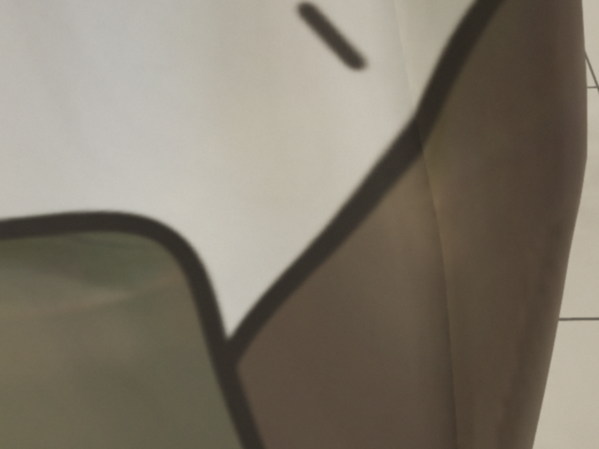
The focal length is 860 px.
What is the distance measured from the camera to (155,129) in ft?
0.94

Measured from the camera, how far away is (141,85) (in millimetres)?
278

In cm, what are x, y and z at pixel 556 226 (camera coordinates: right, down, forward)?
(10.0, 0.1, 33.3)

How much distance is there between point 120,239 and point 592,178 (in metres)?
1.28

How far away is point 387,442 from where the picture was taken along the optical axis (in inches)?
14.88

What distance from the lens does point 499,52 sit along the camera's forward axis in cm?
28.2

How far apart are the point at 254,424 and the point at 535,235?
5.58 inches

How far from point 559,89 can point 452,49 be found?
0.163 ft

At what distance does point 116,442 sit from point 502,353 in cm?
16.8

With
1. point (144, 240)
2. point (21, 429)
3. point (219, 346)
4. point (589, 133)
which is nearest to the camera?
point (144, 240)

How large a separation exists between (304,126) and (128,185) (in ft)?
0.21

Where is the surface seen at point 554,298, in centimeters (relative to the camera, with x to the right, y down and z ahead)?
(11.2, 3.2, 37.5)

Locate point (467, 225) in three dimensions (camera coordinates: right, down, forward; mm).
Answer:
(61, 0, 311)

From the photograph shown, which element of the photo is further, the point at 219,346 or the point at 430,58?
the point at 219,346

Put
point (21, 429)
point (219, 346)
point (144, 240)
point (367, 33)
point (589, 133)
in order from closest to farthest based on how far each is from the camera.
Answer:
point (367, 33) → point (144, 240) → point (219, 346) → point (21, 429) → point (589, 133)

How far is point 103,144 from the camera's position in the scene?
11.30 inches

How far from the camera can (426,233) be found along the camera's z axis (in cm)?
30.9

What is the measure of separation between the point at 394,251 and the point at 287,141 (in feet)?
0.19

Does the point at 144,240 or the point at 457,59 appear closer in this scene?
the point at 457,59

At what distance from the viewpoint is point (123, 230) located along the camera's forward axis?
0.30 m

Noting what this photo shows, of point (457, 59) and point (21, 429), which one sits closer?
point (457, 59)

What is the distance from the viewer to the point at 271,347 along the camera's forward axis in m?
0.34

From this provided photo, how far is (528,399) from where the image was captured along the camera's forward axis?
0.41 metres
